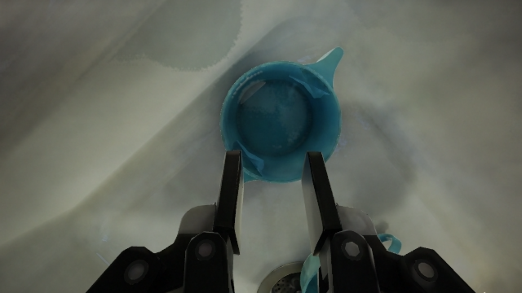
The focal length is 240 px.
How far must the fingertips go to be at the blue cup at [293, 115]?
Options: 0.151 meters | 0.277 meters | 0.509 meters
0.151 meters
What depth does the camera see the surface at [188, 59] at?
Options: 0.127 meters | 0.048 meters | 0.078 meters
0.127 meters
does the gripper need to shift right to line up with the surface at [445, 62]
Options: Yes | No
Yes
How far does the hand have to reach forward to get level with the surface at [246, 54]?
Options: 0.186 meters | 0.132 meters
0.132 meters
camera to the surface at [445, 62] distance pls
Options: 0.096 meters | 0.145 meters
0.145 meters
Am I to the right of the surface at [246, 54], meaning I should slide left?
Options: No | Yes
Yes
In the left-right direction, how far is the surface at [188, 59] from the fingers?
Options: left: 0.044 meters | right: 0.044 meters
left: 0.044 meters
